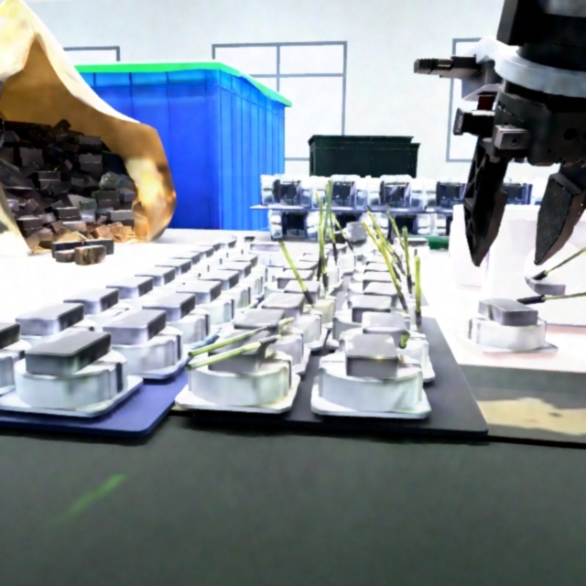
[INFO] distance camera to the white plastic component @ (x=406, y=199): 921 millimetres.
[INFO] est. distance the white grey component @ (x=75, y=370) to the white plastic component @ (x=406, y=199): 734 millimetres.
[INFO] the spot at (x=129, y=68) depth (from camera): 1115 millimetres.
